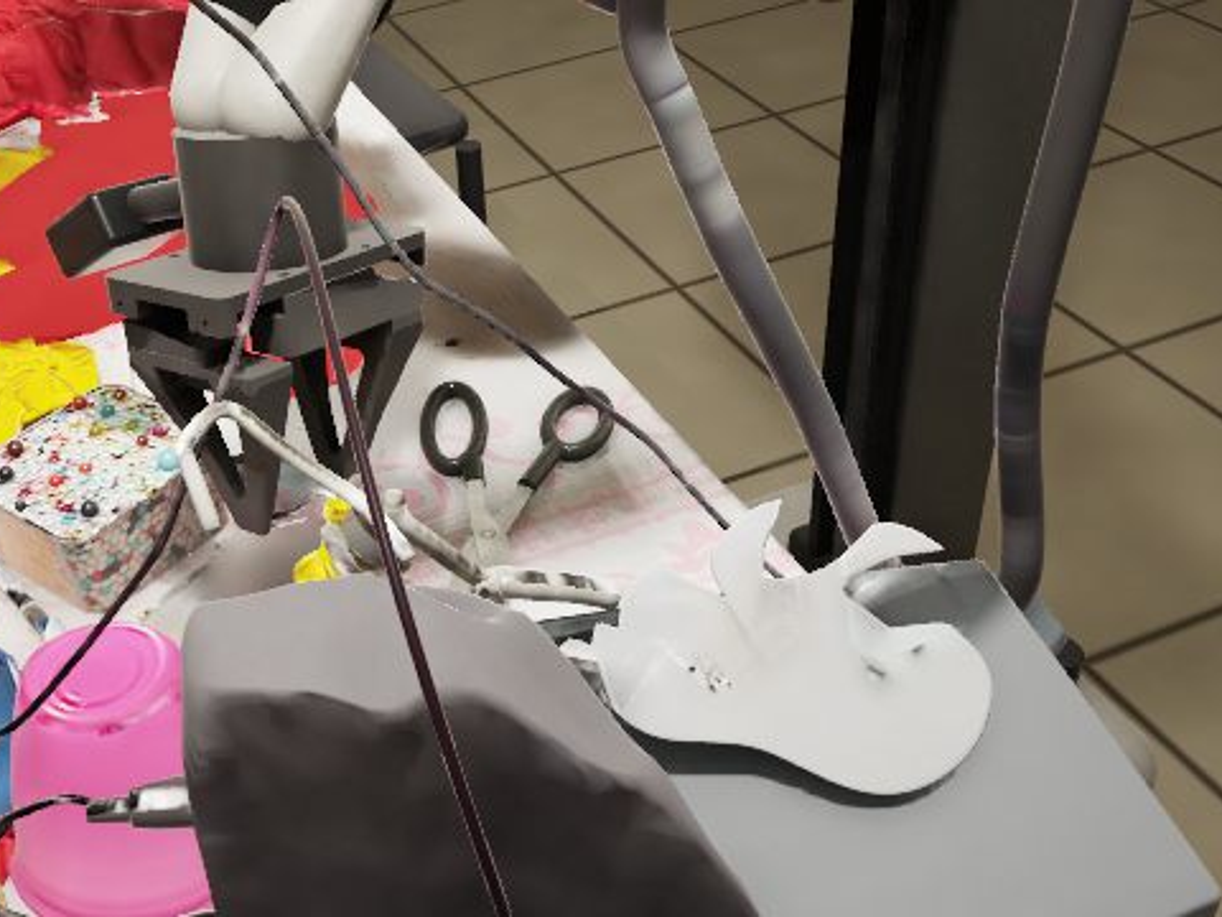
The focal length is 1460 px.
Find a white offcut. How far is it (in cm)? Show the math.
Pixel: (902, 694)
Edges: (627, 591), (992, 688)
Apparent span = sqrt((992 - 627)^2 + (688 - 591)^2) = 378 px
Real span: about 9.1 cm
Distance from the camera = focal length * real span / apparent span = 1460 * 9.1 / 378 = 35.1 cm
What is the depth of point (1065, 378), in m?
1.993
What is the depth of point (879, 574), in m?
0.389
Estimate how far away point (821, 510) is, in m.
1.305
